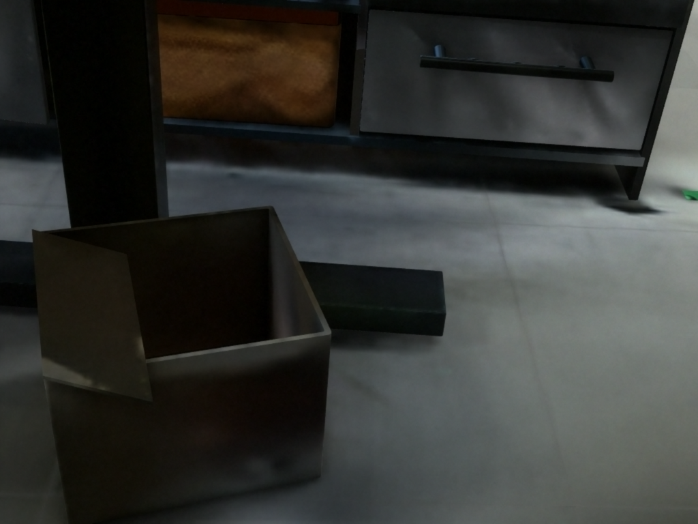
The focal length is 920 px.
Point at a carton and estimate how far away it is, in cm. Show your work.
Location: (234, 393)
Endpoints: (43, 378), (329, 349)
Apparent span = √((329 - 43)² + (378 - 349)²) = 287 px
True span ≈ 18.9 cm
Depth = focal length × true span / apparent span = 920 × 18.9 / 287 = 60.6 cm
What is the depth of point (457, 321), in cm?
88.8
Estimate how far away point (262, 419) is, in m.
0.66
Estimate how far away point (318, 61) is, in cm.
101.9
